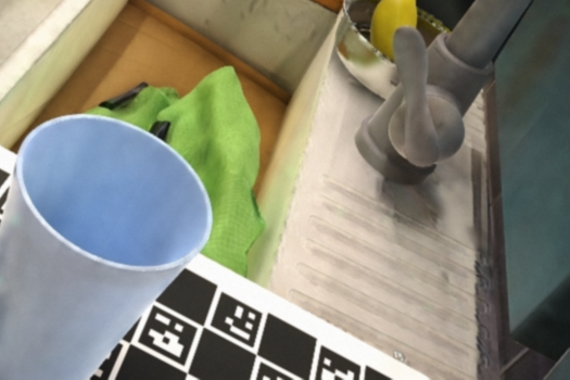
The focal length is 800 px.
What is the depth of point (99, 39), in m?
0.583
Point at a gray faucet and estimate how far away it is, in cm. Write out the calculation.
Location: (501, 14)
Endpoints: (471, 6), (510, 32)
Size in the image = √((510 − 471)² + (32 − 6)²) = 47 px
Actual size ≈ 2.3 cm
Distance from the camera = focal length × actual size / size in the image = 800 × 2.3 / 47 = 39.1 cm
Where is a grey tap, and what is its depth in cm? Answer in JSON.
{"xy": [435, 133], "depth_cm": 39.5}
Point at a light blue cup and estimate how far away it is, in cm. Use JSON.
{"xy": [75, 264], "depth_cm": 17.4}
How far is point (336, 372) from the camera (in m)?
0.276
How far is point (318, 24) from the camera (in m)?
0.608
